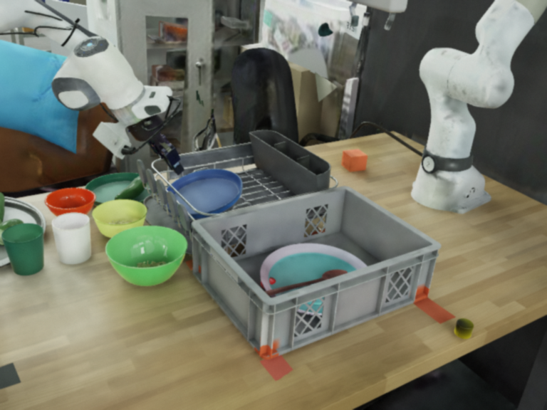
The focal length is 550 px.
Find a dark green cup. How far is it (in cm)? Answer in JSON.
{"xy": [21, 256], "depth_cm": 106.0}
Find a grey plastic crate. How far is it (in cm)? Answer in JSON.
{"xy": [229, 285], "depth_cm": 100.1}
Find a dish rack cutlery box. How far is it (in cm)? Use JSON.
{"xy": [268, 155], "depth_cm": 139.8}
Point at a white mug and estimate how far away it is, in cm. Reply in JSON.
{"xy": [80, 251], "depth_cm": 112.4}
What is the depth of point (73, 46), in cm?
119.4
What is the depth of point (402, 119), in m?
2.00
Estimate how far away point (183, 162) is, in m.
1.39
